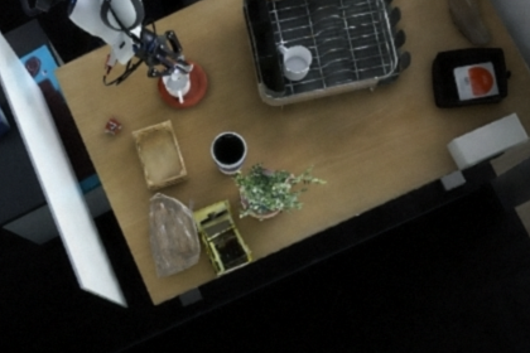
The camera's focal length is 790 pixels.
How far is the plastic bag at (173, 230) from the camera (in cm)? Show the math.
Actual size ≈ 19.8 cm
Opposite edges: (168, 196), (179, 271)
Size in the image = sqrt((179 - 168)^2 + (271 - 196)^2) = 76 px
Distance from the camera = focal length * actual size / size in the image = 790 * 19.8 / 76 = 205.8 cm
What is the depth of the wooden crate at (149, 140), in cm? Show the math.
Actual size ≈ 17.1 cm
Opposite edges: (150, 126), (168, 185)
Size in the image = sqrt((168 - 150)^2 + (185 - 126)^2) = 62 px
Distance from the camera = focal length * actual size / size in the image = 790 * 17.1 / 62 = 217.9 cm
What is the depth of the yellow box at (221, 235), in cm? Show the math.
Actual size ≈ 18.1 cm
Opposite edges: (209, 205), (234, 268)
Size in the image = sqrt((234 - 209)^2 + (268 - 205)^2) = 68 px
Distance from the camera = focal length * actual size / size in the image = 790 * 18.1 / 68 = 210.3 cm
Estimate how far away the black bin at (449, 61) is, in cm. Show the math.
Actual size ≈ 19.5 cm
Opposite edges: (433, 81), (510, 72)
Size in the image = sqrt((510 - 433)^2 + (81 - 72)^2) = 78 px
Distance from the camera = focal length * actual size / size in the image = 790 * 19.5 / 78 = 197.5 cm
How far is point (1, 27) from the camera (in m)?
3.131
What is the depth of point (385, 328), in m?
2.823
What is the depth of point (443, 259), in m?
2.828
